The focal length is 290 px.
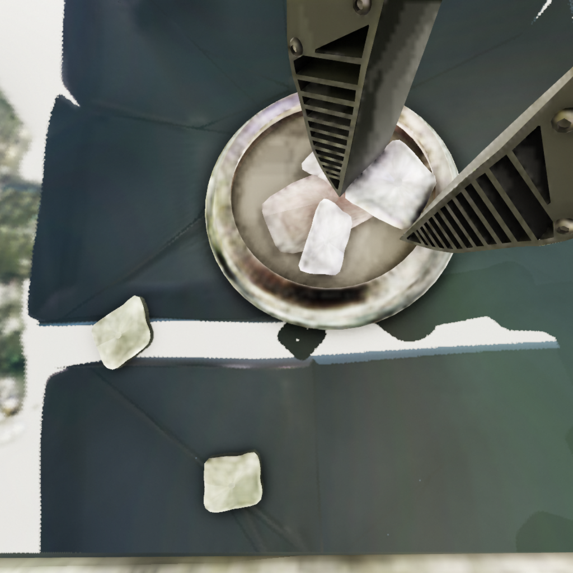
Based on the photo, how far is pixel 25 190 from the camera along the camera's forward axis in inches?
6.57

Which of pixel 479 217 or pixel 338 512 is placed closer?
pixel 479 217

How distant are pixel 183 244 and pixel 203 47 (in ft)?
0.387

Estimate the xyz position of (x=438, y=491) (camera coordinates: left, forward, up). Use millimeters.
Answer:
(-64, 123, -87)

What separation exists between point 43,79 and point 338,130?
205 millimetres

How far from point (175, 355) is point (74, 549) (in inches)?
3.87

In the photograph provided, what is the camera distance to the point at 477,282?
0.440ft

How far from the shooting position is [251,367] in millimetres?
139

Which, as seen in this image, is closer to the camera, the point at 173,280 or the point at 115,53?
the point at 173,280

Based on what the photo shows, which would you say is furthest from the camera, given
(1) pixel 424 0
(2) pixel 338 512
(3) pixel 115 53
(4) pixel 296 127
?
(3) pixel 115 53

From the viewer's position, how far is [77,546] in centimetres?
13.5

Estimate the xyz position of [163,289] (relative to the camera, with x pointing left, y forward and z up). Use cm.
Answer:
(6.3, 14.9, -0.1)

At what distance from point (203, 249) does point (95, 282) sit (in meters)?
0.061

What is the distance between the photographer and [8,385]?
150 millimetres

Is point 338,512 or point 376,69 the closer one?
point 376,69

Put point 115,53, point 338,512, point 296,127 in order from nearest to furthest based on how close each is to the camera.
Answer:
point 338,512 < point 296,127 < point 115,53

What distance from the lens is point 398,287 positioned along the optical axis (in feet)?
0.391

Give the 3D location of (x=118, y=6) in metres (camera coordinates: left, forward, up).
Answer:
(0.103, 0.180, 0.172)

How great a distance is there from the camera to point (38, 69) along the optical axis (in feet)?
0.587

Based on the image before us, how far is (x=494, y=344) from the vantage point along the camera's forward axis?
0.129 m

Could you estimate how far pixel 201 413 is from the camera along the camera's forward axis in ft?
0.453

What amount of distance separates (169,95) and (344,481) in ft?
0.717

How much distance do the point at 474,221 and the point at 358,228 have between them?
6.7 centimetres
